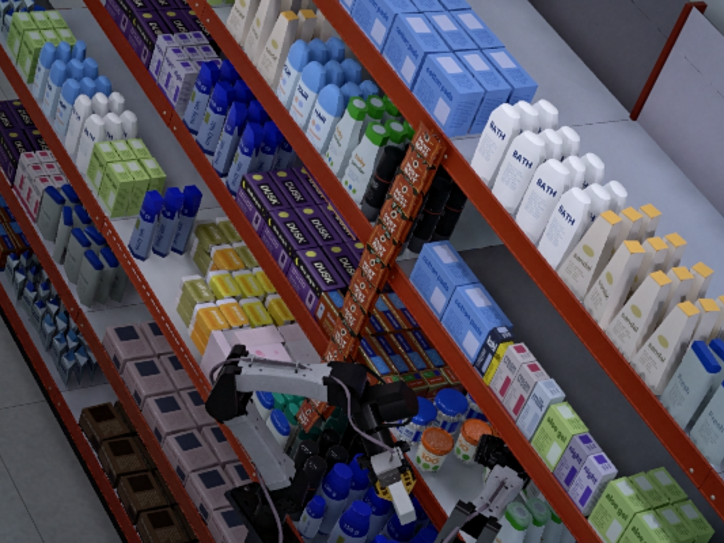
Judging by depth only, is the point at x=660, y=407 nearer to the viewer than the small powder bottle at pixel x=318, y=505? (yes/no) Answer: Yes.
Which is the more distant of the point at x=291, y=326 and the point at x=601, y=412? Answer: point at x=291, y=326
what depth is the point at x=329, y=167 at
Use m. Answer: 3.81
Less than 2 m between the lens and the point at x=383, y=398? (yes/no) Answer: No.
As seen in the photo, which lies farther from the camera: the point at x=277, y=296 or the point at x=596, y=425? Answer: point at x=277, y=296
